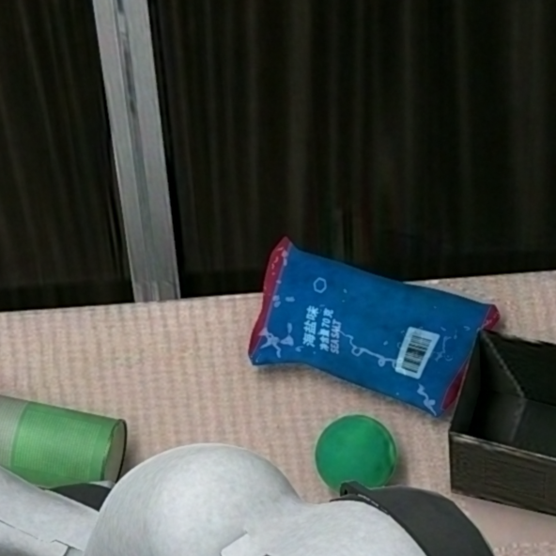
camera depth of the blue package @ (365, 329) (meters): 2.62
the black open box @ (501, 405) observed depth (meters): 2.63
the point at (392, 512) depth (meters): 1.78
